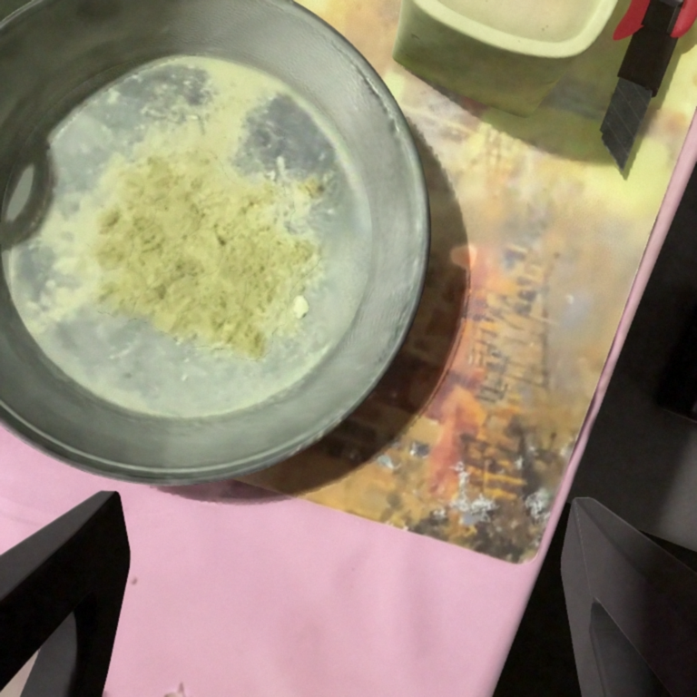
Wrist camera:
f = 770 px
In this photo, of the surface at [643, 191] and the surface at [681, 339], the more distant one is the surface at [681, 339].
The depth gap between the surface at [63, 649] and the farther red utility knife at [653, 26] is 0.29 meters.
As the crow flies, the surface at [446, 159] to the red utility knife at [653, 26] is 0.12 meters.
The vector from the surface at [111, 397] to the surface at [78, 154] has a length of 0.12 meters.
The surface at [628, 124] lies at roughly 0.40 meters from the camera.
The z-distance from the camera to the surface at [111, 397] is 0.40 meters.
